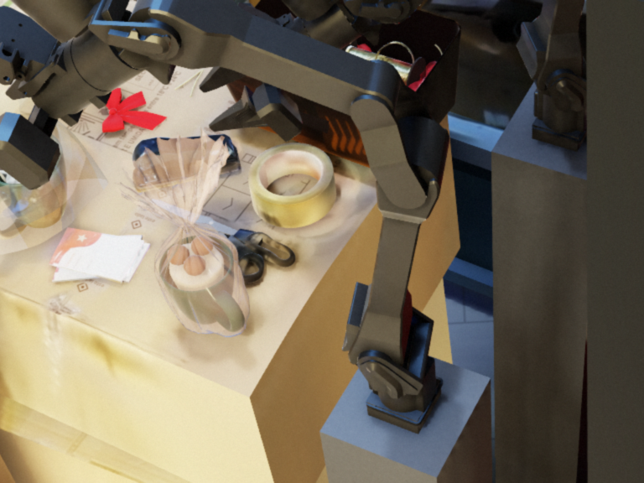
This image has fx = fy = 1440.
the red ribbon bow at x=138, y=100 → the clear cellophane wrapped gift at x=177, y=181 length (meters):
0.4
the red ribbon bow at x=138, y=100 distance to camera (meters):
1.9
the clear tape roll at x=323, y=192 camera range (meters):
1.7
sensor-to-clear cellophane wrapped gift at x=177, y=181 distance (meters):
1.5
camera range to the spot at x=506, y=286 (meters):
2.0
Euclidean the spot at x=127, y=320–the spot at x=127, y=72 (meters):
0.5
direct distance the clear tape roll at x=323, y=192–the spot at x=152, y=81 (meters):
0.4
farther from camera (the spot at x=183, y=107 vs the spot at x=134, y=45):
spot at x=183, y=107
